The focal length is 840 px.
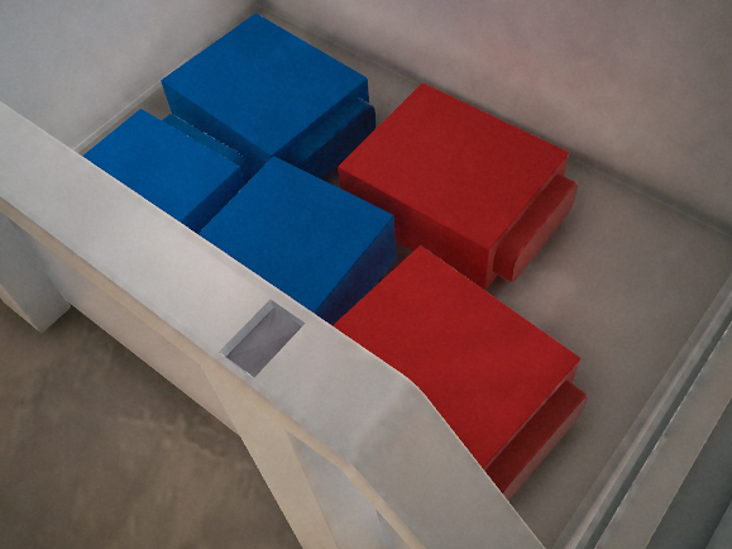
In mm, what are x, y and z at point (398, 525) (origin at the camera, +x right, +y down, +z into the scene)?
(3, 25, 83)

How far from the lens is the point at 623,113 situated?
0.18 metres

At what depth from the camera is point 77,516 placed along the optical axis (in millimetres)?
159

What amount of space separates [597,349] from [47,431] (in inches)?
4.44

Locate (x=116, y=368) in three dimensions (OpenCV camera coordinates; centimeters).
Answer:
(-5.3, 2.0, 17.7)

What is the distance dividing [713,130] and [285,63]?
0.10m

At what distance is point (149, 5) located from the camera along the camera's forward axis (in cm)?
20.6

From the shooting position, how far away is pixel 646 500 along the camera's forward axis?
0.10 meters

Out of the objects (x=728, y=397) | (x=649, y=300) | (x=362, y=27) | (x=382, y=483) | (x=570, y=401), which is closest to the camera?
(x=382, y=483)

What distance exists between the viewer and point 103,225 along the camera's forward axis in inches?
3.80

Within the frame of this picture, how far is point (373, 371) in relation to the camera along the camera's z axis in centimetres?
8.4

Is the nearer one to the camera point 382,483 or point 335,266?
point 382,483

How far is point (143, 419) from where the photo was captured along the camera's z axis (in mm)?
170

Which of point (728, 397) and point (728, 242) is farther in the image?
point (728, 242)

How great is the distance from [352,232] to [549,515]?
0.07 meters

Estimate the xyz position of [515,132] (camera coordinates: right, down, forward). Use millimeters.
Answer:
(33, -31, 184)

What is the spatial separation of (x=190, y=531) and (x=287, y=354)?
0.09m

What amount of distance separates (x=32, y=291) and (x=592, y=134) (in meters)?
0.13

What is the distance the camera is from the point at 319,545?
0.14 m

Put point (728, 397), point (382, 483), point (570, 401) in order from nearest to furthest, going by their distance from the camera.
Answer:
point (382, 483) → point (728, 397) → point (570, 401)

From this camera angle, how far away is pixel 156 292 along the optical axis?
91 millimetres

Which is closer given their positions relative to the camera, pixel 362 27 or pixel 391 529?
pixel 391 529

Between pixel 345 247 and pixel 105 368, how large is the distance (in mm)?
58
